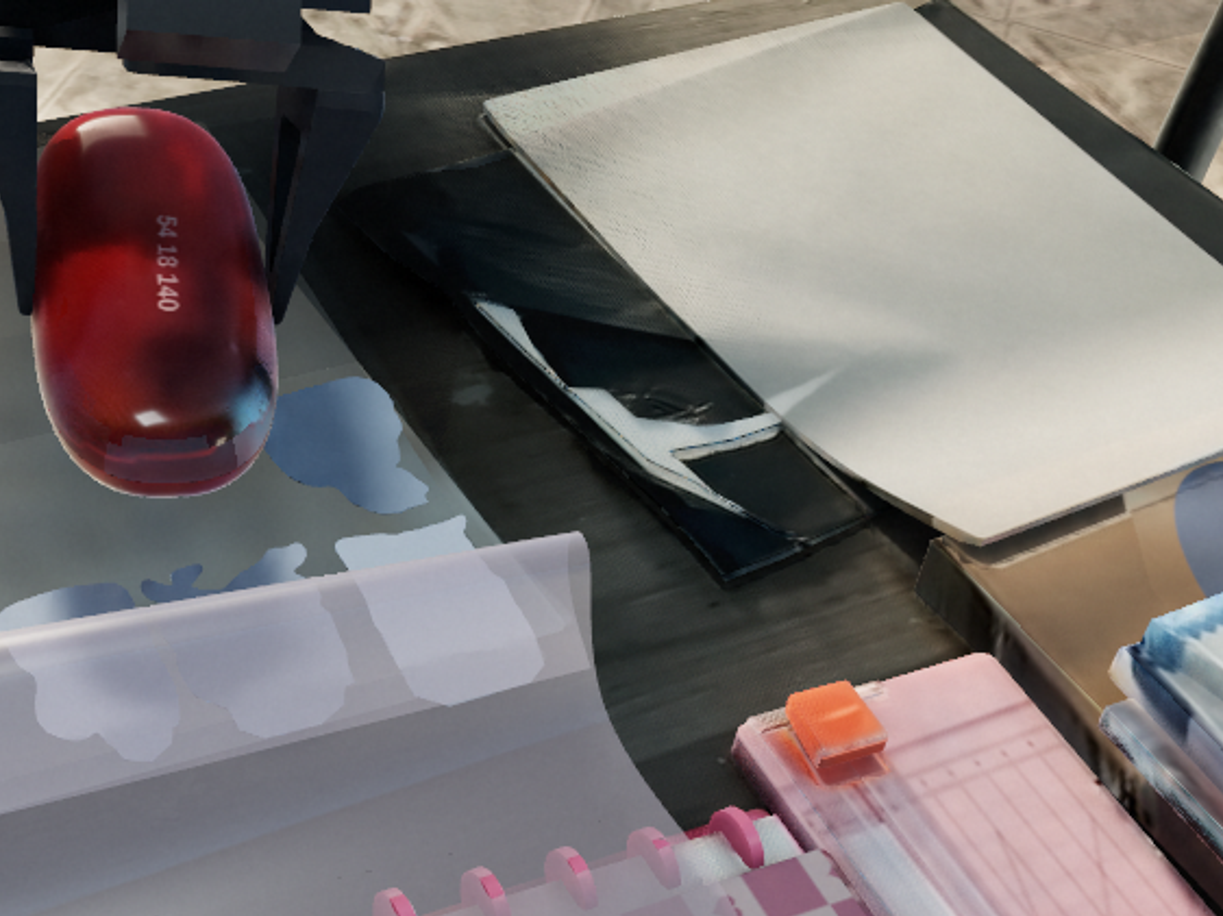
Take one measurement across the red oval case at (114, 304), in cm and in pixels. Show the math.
Real span: about 6.7 cm
Endpoints: (32, 313), (267, 290)
Apparent span = sqrt((267 - 32)^2 + (313 - 290)^2) = 236 px
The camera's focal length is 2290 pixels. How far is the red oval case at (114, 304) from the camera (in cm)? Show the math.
Depth = focal length * real span / apparent span = 2290 * 6.7 / 236 = 65.0 cm
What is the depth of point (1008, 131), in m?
0.955
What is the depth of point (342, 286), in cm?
83.0
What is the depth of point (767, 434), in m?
0.798
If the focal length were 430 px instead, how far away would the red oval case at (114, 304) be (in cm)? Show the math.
Depth = focal length * real span / apparent span = 430 * 6.7 / 236 = 12.2 cm
